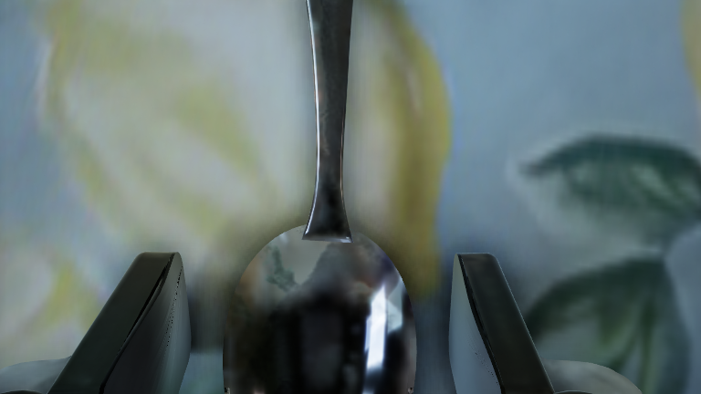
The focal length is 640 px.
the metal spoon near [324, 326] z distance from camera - 11.4 cm
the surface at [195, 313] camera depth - 11.7 cm
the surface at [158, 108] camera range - 11.8 cm
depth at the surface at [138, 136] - 11.8 cm
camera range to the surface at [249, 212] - 11.7 cm
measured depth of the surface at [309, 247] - 11.0 cm
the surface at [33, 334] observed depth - 11.7 cm
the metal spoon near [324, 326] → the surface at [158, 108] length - 5.0 cm
